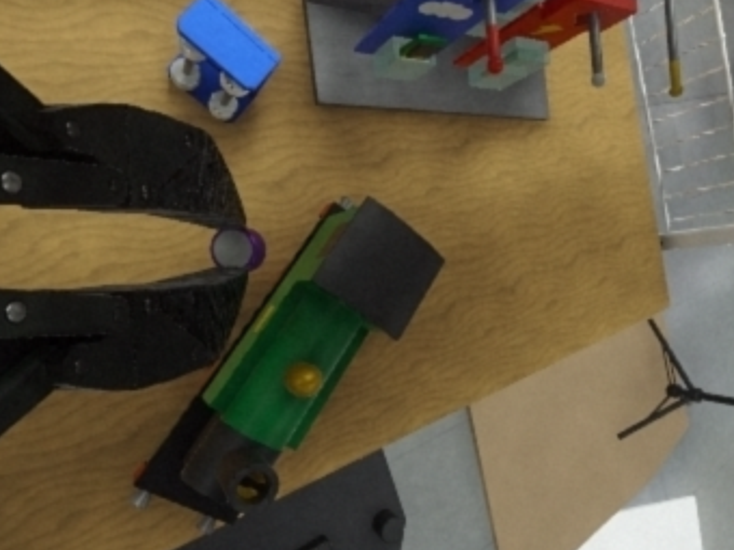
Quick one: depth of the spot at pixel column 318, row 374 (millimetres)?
213 millimeters.

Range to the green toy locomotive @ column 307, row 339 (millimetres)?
225 millimeters.

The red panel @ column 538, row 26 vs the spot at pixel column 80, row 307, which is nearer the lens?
The spot at pixel column 80, row 307.

